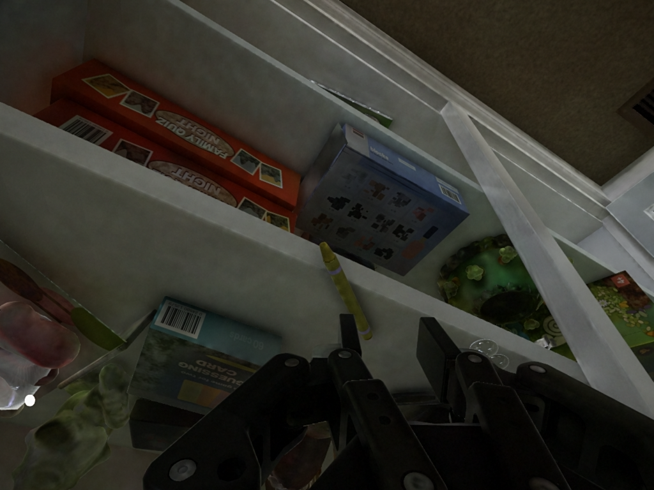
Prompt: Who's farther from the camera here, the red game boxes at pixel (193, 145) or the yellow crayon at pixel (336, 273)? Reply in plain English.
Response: I'd go with the red game boxes.

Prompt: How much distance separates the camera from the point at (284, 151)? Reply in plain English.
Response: It's about 46.9 cm away.

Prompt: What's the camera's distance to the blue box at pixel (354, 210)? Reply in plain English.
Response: That's 45.3 cm.

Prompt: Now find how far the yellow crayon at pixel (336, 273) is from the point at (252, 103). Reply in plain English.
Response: About 31.2 cm.

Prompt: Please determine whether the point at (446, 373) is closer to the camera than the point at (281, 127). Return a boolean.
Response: true

